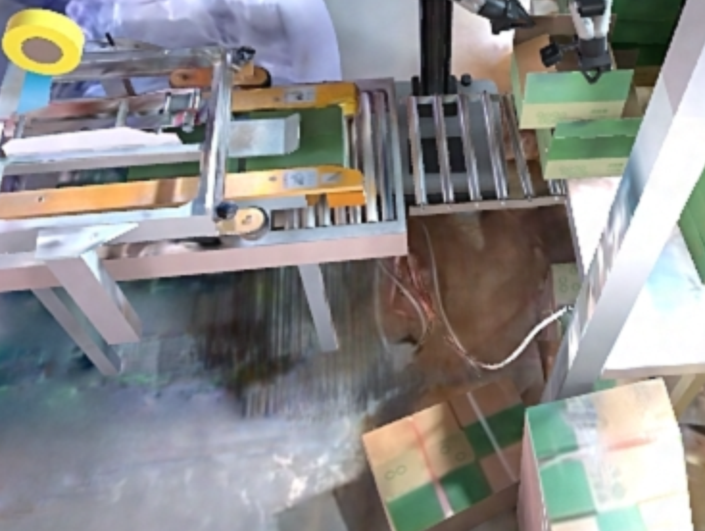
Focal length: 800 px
depth to the box taping machine at [104, 208] (m) = 2.0
the spot at [121, 50]–the box taping machine at [104, 208] distance (m) = 0.4
camera depth of the spot at [552, 124] (m) = 1.8
the spot at [440, 141] z-depth (m) = 2.1
